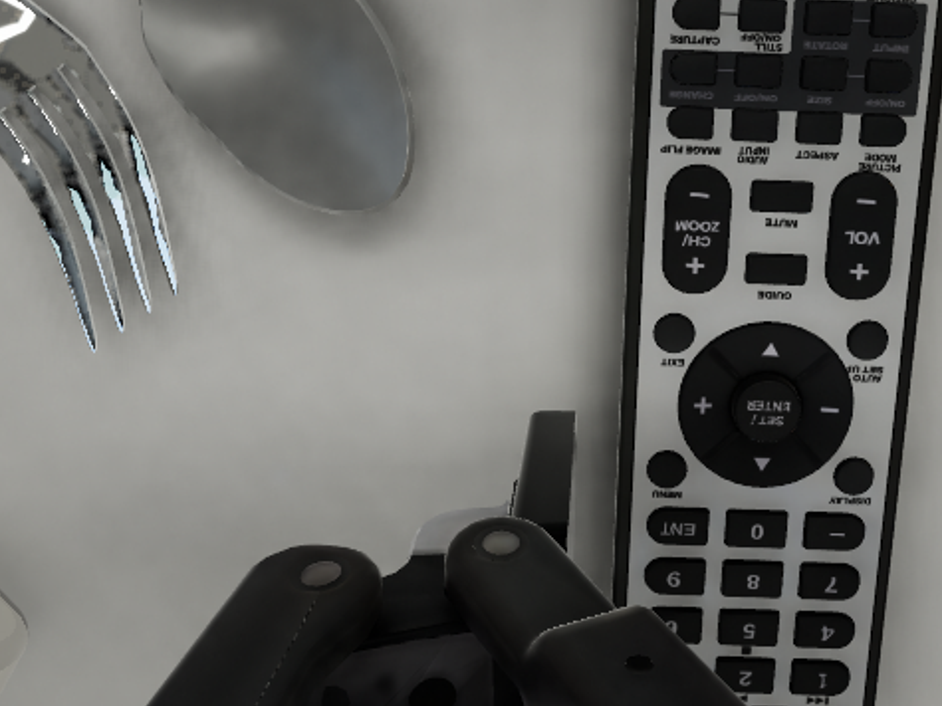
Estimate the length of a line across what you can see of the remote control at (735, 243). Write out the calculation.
True size ~ 5.0 cm
Endpoints: (626, 232), (923, 263)
Apparent size = sqrt((923 - 626)**2 + (263 - 232)**2) = 299 px
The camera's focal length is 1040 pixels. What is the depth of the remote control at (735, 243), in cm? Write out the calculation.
Distance = focal length * true size / apparent size = 1040 * 5.0 / 299 = 17.4 cm
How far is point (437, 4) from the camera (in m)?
0.187
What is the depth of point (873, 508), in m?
0.185
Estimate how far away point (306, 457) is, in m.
0.206
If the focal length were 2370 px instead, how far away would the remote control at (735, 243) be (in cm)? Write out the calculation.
Distance = focal length * true size / apparent size = 2370 * 5.0 / 299 = 39.6 cm
